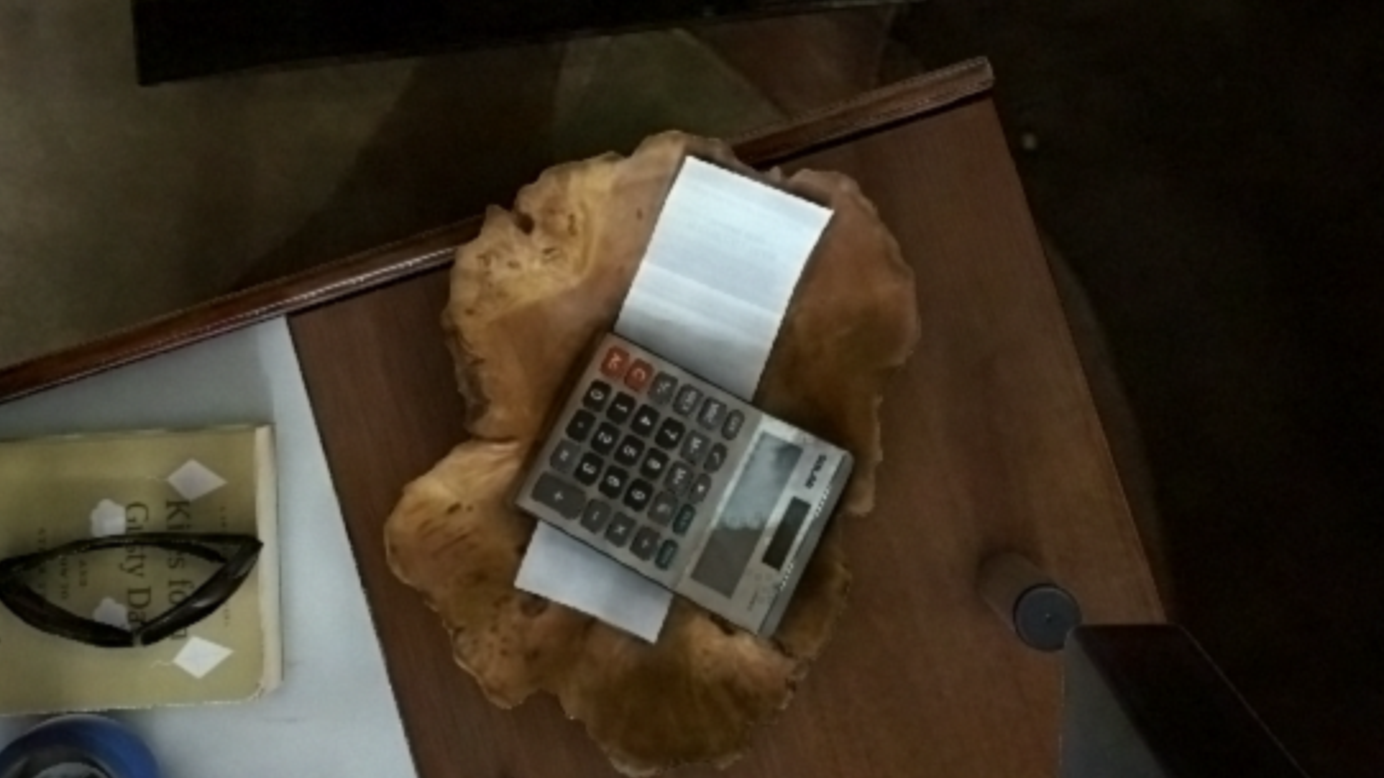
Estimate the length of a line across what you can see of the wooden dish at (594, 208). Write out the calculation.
Real span ≈ 29.2 cm
Edge pixels: (570, 716), (728, 145)
Span in the image = √((728 - 570)² + (716 - 145)²) = 592 px
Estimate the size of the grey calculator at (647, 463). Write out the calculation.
Real span ≈ 14.2 cm
Edge pixels: (558, 418), (813, 549)
Span in the image = √((813 - 558)² + (549 - 418)²) = 287 px
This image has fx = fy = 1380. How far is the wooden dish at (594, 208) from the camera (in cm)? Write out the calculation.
Depth = focal length · real span / span in the image = 1380 · 29.2 / 592 = 68.1 cm
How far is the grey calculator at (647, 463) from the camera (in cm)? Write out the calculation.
Depth = focal length · real span / span in the image = 1380 · 14.2 / 287 = 68.3 cm
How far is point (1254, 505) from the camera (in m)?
1.108
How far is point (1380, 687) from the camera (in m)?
1.094
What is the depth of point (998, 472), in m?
0.725
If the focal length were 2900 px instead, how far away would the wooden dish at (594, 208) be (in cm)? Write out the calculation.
Depth = focal length · real span / span in the image = 2900 · 29.2 / 592 = 143.0 cm
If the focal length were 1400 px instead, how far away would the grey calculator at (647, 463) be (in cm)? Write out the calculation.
Depth = focal length · real span / span in the image = 1400 · 14.2 / 287 = 69.3 cm
